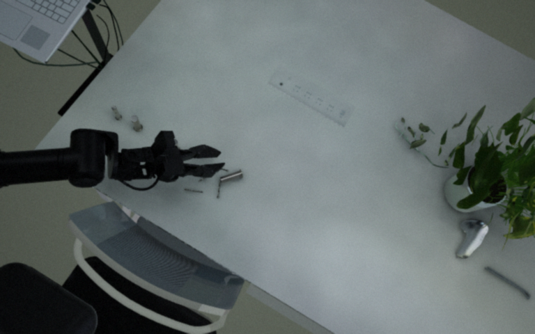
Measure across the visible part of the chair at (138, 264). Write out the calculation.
Physical span ≈ 43.3 cm
Opposite edges: (68, 222), (225, 317)
Span in the image = √((225 − 68)² + (317 − 222)²) = 184 px
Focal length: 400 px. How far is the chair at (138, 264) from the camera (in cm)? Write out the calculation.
Distance = focal length × physical span / span in the image = 400 × 43.3 / 184 = 94.1 cm
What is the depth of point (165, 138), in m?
0.92
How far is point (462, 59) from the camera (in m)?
1.44
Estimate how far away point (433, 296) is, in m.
1.15
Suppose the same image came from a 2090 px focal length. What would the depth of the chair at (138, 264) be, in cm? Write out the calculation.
Distance = focal length × physical span / span in the image = 2090 × 43.3 / 184 = 491.8 cm
